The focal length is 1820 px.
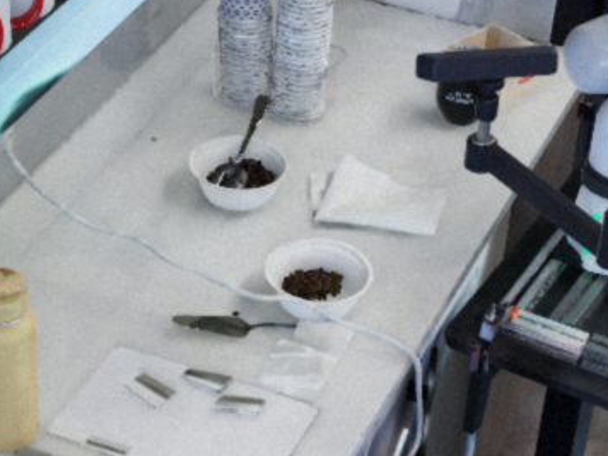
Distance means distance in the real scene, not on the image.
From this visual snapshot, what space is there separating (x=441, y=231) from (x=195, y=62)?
0.593 m

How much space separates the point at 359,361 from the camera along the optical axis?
2.501 metres

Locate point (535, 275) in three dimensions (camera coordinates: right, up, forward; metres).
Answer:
(0.341, -0.071, 2.709)

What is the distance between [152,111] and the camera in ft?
9.795

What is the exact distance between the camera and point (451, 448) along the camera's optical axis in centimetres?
303.8

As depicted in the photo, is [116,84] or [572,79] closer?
[572,79]

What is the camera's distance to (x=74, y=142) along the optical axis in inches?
107.51

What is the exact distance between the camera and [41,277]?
2616 mm

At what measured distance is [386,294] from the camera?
2628 mm

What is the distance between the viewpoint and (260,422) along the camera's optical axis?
237.8 centimetres

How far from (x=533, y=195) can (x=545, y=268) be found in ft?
1.898

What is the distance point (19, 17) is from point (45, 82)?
7.1 centimetres

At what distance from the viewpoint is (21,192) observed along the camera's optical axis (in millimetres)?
2606

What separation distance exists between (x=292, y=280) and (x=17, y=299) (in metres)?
0.532

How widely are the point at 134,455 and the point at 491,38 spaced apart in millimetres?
1186

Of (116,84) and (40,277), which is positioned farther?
(116,84)

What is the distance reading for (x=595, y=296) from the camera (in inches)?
104.67

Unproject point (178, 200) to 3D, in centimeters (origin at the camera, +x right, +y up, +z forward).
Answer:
(-19.3, 4.2, 279.5)

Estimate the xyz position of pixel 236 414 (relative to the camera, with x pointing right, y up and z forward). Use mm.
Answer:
(-89, -245, 2389)

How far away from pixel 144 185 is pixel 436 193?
17.80 inches
